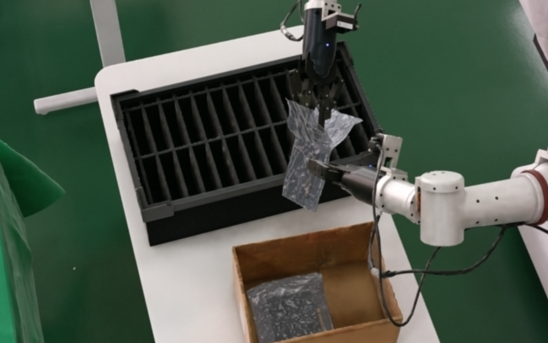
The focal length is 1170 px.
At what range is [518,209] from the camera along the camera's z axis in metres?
2.04

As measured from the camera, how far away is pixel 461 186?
198.2cm

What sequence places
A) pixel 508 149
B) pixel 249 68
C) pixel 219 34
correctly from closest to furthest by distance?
pixel 249 68 → pixel 508 149 → pixel 219 34

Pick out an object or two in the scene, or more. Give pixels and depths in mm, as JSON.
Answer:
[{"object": "plastic package", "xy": [304, 196], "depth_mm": 2347}]

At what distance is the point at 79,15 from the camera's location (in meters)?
4.00

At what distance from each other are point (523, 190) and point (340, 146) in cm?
74.3

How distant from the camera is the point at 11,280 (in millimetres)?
2653

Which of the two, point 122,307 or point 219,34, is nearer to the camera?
point 122,307

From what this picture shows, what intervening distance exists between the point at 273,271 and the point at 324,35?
53.8 centimetres

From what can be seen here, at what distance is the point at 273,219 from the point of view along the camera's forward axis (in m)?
2.67

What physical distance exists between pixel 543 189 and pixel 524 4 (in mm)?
414

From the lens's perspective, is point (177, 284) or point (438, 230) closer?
point (438, 230)

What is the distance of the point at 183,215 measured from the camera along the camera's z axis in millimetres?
2562

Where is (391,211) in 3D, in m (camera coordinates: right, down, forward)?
(0.215, 0.073, 2.131)

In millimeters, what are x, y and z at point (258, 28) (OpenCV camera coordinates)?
(-52, -481, 3950)

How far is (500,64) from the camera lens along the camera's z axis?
3847 millimetres

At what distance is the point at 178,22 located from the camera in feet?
13.03

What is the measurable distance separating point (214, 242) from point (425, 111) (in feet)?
4.33
